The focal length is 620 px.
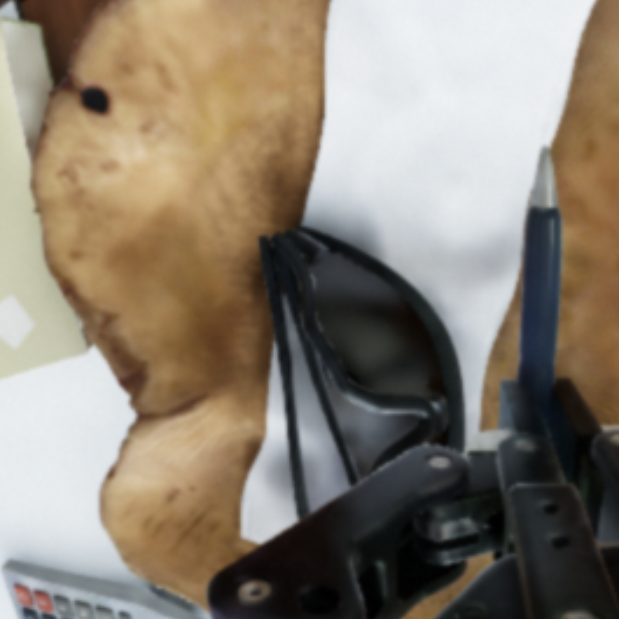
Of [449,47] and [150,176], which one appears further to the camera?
[150,176]

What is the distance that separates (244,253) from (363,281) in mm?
47

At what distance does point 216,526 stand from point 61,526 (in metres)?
0.118

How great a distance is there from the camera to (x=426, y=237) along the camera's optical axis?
22.0cm

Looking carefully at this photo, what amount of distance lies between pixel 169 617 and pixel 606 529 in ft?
0.801

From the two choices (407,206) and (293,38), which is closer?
(293,38)

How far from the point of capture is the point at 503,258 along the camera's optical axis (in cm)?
21.2

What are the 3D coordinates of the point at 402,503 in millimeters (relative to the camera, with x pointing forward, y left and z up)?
(102, -16, -33)

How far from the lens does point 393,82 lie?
19.2 centimetres

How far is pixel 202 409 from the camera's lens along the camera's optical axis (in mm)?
219

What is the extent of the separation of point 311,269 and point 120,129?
80 mm

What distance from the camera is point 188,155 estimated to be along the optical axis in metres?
0.204

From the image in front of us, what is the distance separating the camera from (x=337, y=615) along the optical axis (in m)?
0.076

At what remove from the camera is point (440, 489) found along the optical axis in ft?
0.351

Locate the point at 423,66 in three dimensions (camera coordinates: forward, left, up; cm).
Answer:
(18.7, -3.5, 7.8)

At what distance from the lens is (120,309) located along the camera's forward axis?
0.207 m
